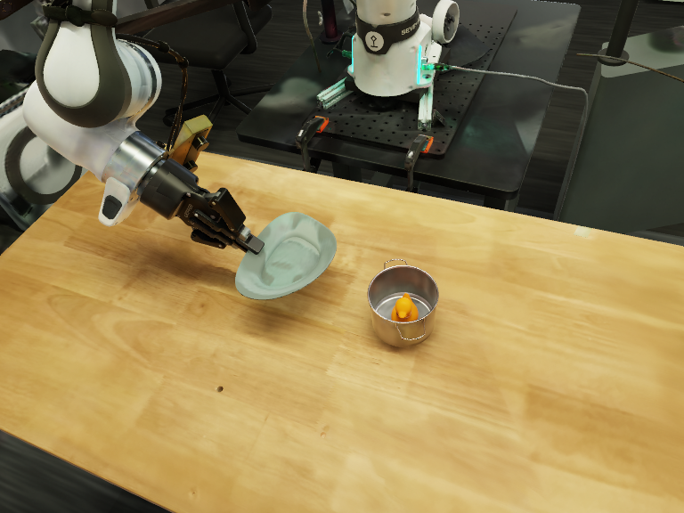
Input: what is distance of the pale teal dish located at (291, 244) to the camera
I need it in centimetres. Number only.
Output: 77.7
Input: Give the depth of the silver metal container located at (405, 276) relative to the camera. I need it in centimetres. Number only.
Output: 74.2
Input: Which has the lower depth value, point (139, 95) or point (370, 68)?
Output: point (139, 95)
